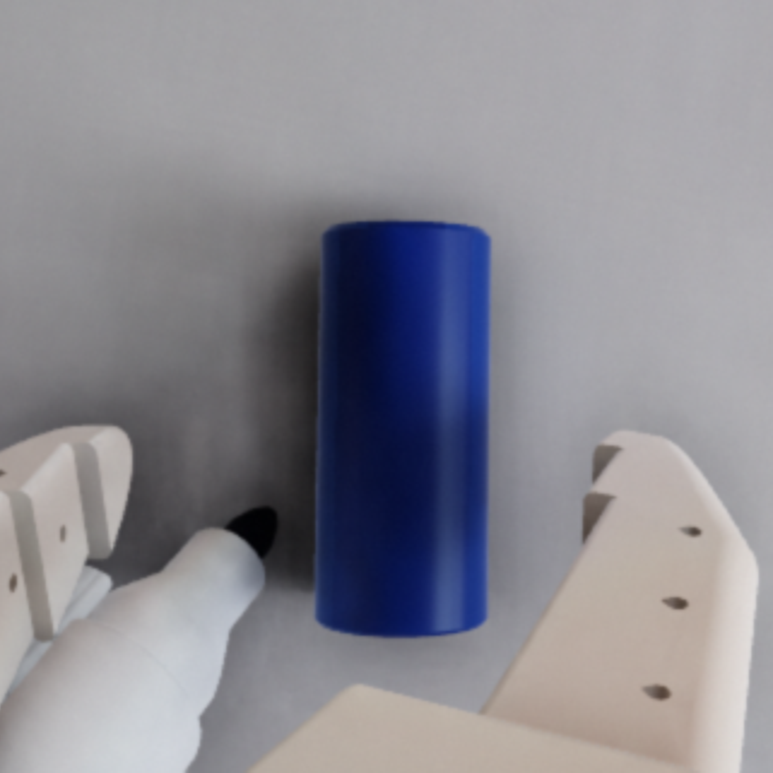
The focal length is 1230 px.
how long is the blue cylinder
Give it in cm. Digits only.

3.7

To pick up the blue cylinder, how wide is it across? Give it in cm. Digits only.

1.6

Can you tell how far the blue cylinder is from the camera? Give it in cm. Digits only.

11.1

